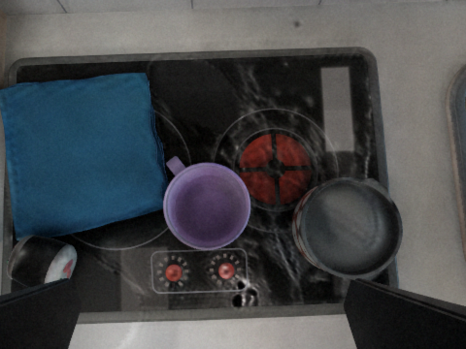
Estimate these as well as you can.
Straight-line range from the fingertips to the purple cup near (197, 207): 16.8 centimeters.
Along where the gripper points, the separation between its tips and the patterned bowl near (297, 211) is 13.1 centimeters.
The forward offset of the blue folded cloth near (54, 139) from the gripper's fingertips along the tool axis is 17.2 centimeters.
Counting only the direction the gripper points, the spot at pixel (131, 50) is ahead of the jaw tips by 22.9 centimeters.
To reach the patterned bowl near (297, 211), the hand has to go right.
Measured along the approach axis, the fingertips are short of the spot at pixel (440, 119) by 19.0 centimeters.
